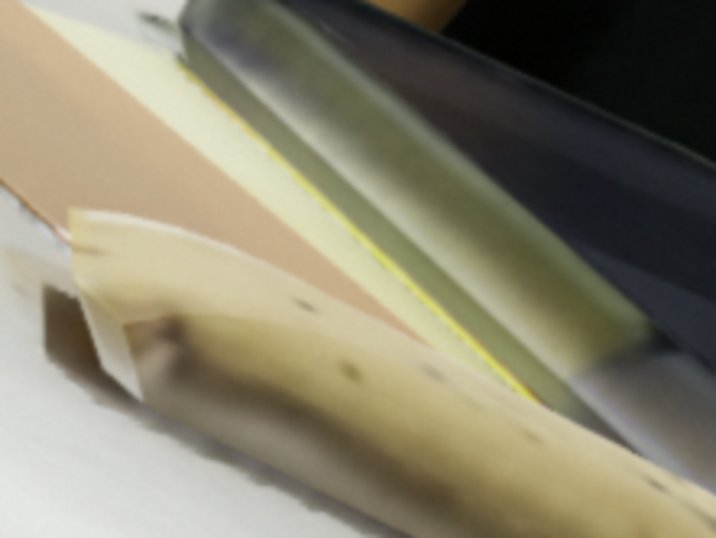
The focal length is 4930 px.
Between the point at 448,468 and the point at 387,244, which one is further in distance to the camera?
the point at 387,244

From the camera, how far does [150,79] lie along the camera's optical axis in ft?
1.538

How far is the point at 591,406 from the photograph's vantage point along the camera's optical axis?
0.417m

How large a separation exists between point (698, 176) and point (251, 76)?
67 mm

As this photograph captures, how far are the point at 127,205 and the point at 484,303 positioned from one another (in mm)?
41

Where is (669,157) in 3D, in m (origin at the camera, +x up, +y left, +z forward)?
(0.012, -0.033, 0.522)

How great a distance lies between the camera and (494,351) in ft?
1.422

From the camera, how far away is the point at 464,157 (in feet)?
1.456

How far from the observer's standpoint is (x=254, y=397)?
34.8 cm

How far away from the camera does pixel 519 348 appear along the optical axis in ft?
1.402

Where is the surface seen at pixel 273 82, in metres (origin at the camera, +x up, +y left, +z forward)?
(0.018, 0.008, 0.469)

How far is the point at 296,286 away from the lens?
0.363 metres

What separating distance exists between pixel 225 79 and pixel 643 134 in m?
0.064

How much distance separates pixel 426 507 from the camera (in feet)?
1.159

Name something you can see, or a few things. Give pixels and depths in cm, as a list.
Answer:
- pale yellow block (477, 503): 35.3 cm

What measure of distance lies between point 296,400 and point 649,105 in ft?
5.154
